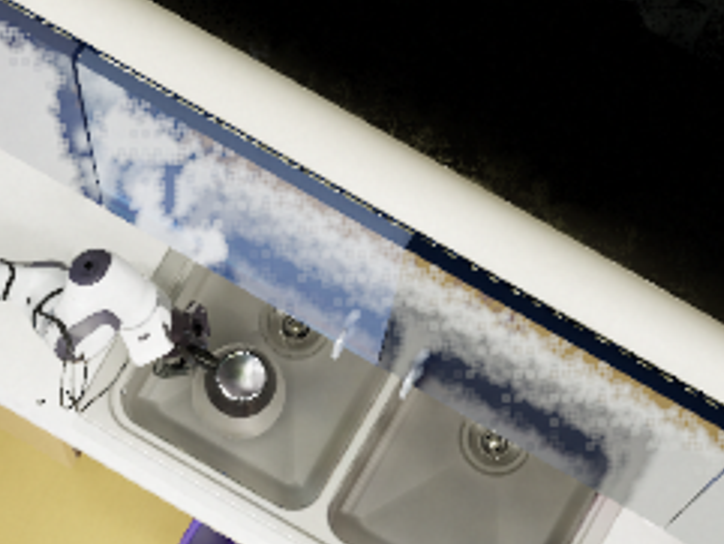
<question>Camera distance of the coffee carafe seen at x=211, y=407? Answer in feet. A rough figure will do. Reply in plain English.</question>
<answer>Approximately 17 feet.</answer>
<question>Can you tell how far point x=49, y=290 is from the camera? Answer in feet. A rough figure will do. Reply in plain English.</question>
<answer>Close to 16 feet.</answer>
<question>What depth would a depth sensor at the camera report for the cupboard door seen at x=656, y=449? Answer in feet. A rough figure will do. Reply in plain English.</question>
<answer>I'd say 13 feet.</answer>
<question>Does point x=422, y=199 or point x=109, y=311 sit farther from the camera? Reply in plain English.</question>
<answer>It's point x=109, y=311.</answer>
